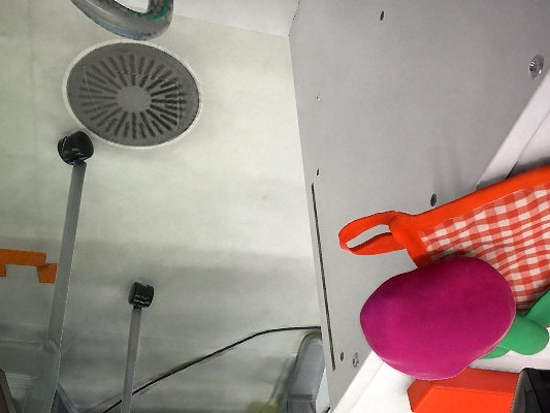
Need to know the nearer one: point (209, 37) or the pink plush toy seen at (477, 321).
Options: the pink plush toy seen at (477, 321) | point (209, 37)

the pink plush toy seen at (477, 321)

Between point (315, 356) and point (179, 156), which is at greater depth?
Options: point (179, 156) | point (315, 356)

point (315, 356)

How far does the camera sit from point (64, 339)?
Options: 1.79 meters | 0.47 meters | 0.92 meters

1.79 meters

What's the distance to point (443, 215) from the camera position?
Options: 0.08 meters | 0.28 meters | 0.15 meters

0.28 meters

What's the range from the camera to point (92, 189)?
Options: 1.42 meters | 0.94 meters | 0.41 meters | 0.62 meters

1.42 meters

